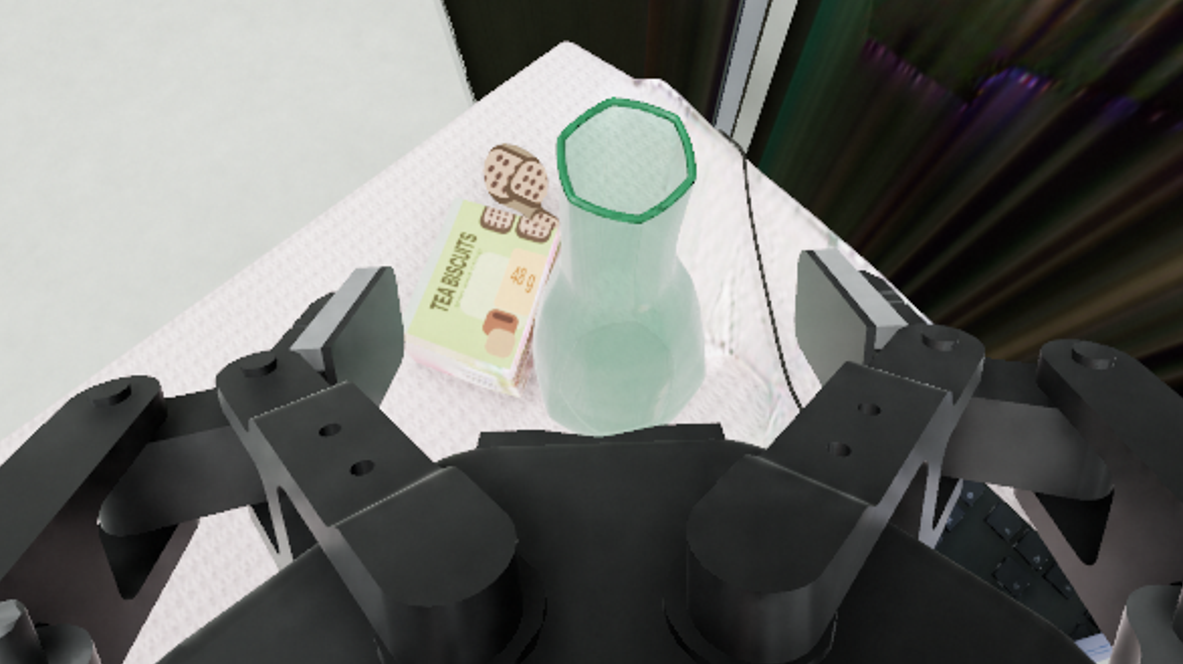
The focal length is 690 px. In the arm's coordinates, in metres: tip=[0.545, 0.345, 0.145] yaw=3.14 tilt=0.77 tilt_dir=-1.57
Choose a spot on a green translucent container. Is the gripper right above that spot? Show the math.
Green translucent container: pixel (624, 350)
Spot straight below the gripper: (606, 434)
Gap right in the picture ≈ 0.009 m
Gap up in the picture ≈ 0.020 m
Picture right, in the arm's axes = (cos(yaw), sin(yaw)) = (cos(3.14), sin(3.14)) = (-1.000, 0.002)
Picture up, in the arm's axes = (-sin(yaw), cos(yaw)) = (-0.002, -1.000)
Move = gap right * picture right + gap up * picture up = 0.009 * (-1.000, 0.002) + 0.020 * (-0.002, -1.000) = (-0.009, -0.020) m
Goal = tip + move = (0.545, 0.345) + (-0.009, -0.020) = (0.536, 0.325) m
Length of the move = sqrt((-0.009)^2 + (-0.020)^2) = 0.022 m
Lined up (within 0.02 m)? 0.022 >= 0.02, so no
